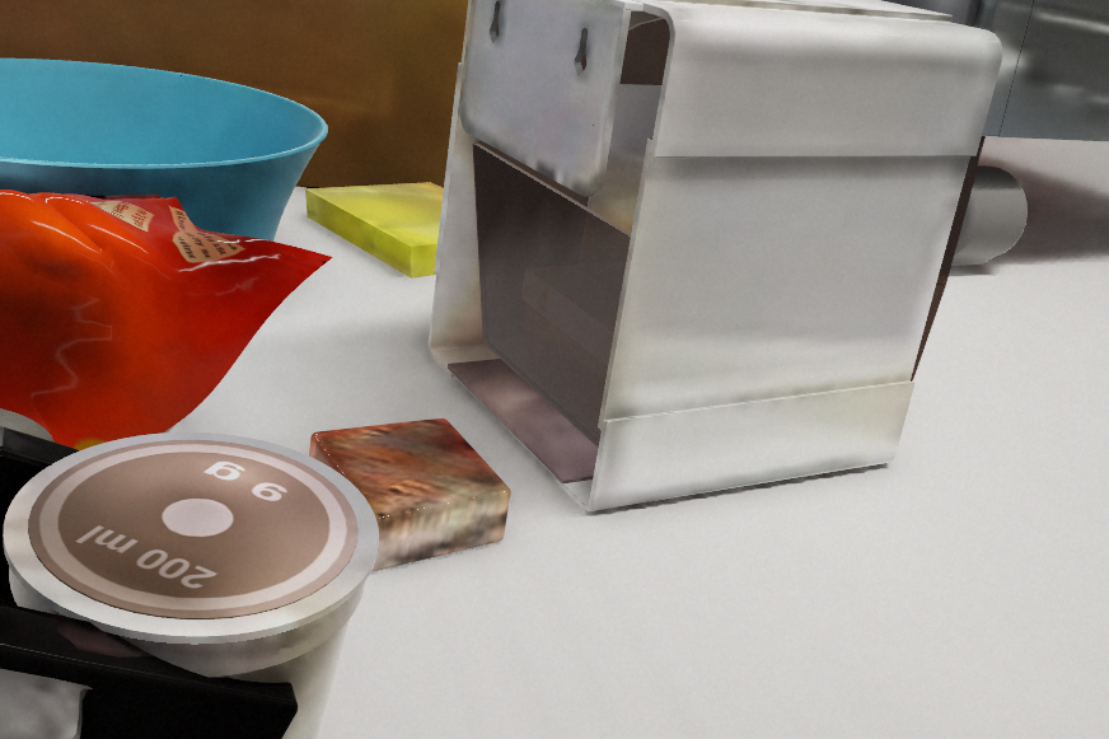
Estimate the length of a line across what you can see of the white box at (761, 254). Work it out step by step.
True size ≈ 16.7 cm
Edge pixels: (440, 217), (948, 276)
Apparent size = √((948 - 440)² + (276 - 217)²) = 511 px
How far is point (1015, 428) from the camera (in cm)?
41.2
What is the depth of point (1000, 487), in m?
0.36
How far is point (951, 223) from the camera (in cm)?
34.2
